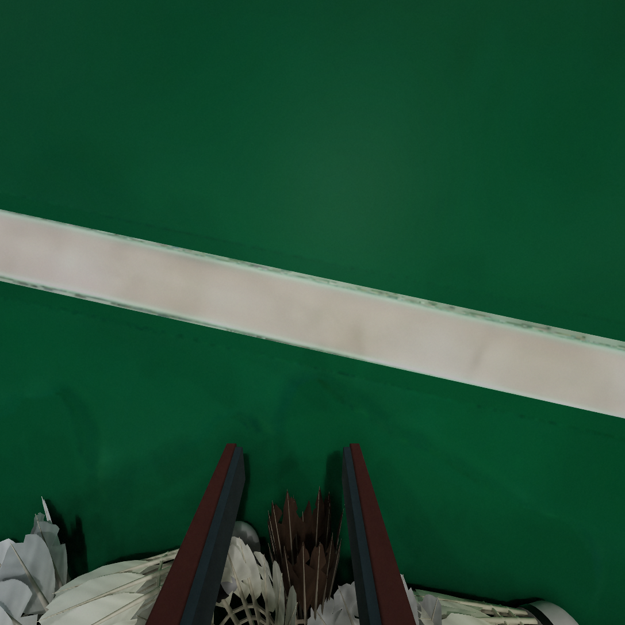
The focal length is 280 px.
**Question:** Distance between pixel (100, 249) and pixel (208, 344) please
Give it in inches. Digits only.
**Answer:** 3.5

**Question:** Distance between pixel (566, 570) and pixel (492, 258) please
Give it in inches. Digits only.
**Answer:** 6.9

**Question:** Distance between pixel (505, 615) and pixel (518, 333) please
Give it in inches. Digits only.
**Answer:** 5.8

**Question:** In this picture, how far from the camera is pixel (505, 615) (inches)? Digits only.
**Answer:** 6.0

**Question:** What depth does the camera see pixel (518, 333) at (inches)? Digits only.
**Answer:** 6.6

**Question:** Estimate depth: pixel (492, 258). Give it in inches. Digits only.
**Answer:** 6.7

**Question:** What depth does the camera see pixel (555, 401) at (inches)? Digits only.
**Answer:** 6.5

